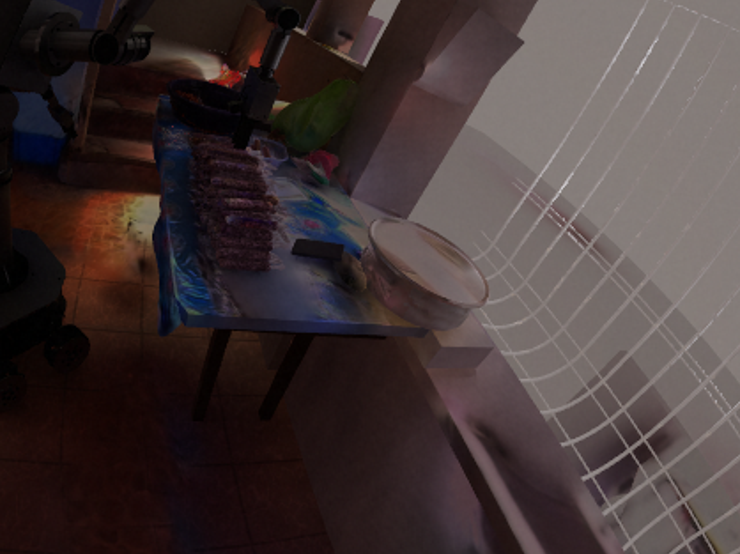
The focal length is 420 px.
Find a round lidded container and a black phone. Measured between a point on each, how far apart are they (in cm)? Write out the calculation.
Round lidded container: pixel (434, 261), depth ~ 95.3 cm
Black phone: pixel (314, 248), depth ~ 95.1 cm
Difference across the image ~ 27.5 cm
Depth difference = 95.3 - 95.1 = 0.2 cm
Distance = sqrt(difference across the image**2 + depth difference**2) = sqrt(27.5**2 + 0.2**2) = 27.5 cm
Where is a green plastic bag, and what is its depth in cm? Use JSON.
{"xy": [321, 117], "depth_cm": 135.0}
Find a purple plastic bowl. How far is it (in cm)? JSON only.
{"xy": [211, 117], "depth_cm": 120.8}
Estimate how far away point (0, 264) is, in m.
1.070
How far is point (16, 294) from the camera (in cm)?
111.3
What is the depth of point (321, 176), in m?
1.294
